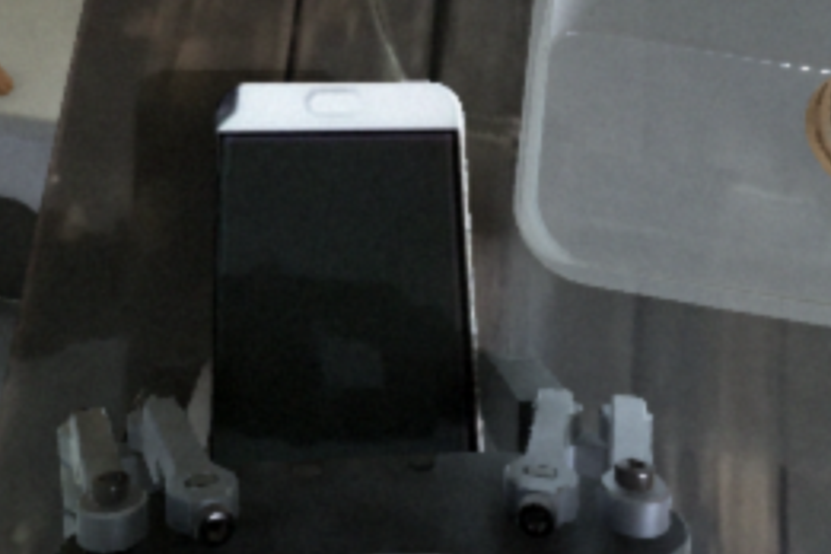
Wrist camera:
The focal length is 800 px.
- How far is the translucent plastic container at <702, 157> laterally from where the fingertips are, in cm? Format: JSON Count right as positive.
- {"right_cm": 13.2}
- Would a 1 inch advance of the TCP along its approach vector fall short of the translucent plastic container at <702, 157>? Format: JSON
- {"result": true}
